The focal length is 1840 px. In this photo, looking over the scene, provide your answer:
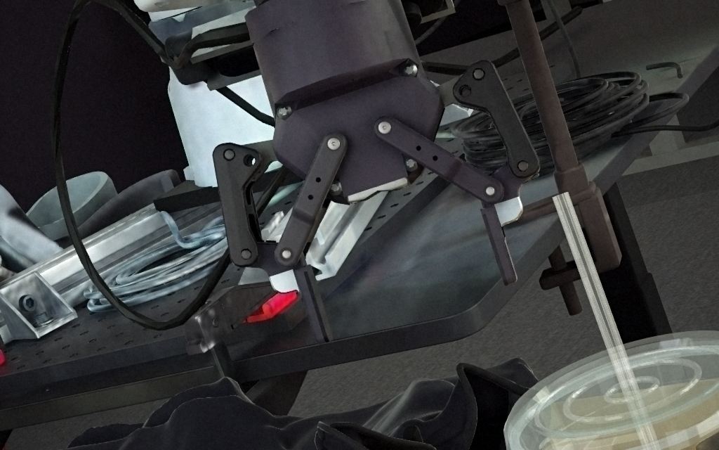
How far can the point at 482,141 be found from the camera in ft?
4.655

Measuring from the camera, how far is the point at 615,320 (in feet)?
6.815

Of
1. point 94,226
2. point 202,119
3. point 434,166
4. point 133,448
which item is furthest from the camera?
point 94,226

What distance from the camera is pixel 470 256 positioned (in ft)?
4.037

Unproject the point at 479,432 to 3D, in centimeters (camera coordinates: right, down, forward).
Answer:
(6.3, 10.9, 96.7)

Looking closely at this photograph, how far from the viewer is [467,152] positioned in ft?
4.701

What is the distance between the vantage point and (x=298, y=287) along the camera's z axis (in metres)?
0.875

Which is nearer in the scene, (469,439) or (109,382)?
(469,439)

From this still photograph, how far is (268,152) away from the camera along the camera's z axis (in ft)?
2.892

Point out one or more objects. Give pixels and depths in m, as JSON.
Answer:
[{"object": "coiled black cable", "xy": [588, 99], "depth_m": 1.389}, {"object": "straw", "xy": [609, 329], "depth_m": 0.645}]

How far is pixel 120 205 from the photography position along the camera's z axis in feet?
5.338

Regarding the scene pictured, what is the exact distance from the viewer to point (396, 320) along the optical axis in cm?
115.0

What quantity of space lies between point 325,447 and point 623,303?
1295 mm

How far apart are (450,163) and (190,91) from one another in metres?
0.652

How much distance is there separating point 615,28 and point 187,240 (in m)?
0.584

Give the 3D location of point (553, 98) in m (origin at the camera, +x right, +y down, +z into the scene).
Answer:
(0.131, -0.086, 1.242)

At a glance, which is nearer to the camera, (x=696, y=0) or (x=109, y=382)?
(x=109, y=382)

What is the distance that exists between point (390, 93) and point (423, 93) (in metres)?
0.015
